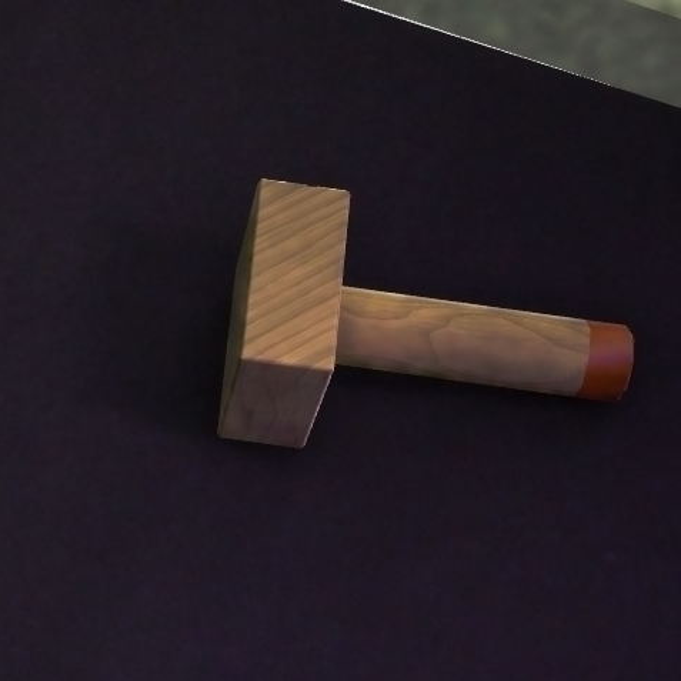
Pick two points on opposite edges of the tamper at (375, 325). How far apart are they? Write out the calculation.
Actual size ≈ 10.8 cm
Edges: (231, 306), (633, 361)
Apparent size = √((633 − 231)² + (361 − 306)²) = 406 px
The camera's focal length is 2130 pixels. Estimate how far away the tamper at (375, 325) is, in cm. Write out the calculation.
Distance from the camera = focal length × actual size / apparent size = 2130 × 10.8 / 406 = 56.7 cm
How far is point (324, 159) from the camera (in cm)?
61.1
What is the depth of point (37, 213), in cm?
61.7
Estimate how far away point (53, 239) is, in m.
0.613
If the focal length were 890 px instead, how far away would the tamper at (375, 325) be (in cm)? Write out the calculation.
Distance from the camera = focal length × actual size / apparent size = 890 × 10.8 / 406 = 23.7 cm
